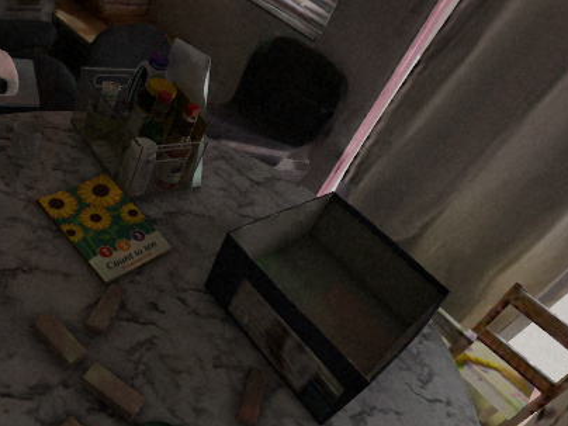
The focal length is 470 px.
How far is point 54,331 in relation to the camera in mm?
567

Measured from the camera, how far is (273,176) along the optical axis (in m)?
1.090

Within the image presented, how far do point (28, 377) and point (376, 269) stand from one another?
0.604 m

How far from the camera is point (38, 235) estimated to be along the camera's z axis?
0.674m

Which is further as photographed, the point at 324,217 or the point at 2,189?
the point at 324,217

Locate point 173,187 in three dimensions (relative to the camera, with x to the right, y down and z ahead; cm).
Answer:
(-21.3, -4.9, 87.8)

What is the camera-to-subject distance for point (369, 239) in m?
0.902

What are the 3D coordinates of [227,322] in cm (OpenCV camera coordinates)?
(-8.9, 16.4, 72.2)

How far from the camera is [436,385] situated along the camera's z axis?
0.829 metres

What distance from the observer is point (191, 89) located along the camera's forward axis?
33.51 inches

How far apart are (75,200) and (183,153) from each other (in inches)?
7.95

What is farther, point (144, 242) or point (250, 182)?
point (250, 182)

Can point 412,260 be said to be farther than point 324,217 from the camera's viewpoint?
No

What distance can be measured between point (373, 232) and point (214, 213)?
300 mm

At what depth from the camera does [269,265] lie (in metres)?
0.854

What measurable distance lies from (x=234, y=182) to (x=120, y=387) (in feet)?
1.734

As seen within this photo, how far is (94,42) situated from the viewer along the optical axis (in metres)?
1.142
